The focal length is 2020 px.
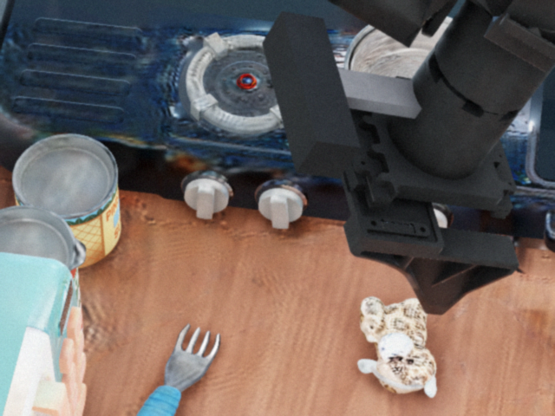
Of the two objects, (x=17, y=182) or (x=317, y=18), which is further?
(x=17, y=182)

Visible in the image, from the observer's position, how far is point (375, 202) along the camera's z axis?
105.9 centimetres

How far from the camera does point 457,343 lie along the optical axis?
4.124 feet

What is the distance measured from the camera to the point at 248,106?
1314 mm

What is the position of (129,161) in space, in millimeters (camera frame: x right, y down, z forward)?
(-95, -30, 1299)

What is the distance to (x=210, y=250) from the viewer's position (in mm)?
1296

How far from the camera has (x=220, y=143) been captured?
1298mm

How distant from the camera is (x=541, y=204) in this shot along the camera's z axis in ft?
4.20

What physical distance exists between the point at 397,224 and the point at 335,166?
0.201ft

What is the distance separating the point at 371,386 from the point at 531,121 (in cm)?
21.0

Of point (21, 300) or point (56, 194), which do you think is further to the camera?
point (56, 194)

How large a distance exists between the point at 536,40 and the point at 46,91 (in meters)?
0.44

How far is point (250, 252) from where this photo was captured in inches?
51.02

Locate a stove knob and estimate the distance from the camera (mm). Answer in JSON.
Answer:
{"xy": [285, 209], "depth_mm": 1287}

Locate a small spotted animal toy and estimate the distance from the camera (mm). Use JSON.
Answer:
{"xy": [395, 339], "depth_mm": 1214}

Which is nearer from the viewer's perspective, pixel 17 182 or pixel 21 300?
pixel 21 300

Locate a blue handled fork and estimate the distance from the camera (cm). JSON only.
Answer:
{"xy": [180, 371], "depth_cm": 123.4}

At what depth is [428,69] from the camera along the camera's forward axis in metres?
1.05

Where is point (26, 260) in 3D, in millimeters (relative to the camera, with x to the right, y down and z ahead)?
(-137, 29, 1101)

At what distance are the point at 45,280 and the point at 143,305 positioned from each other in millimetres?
185
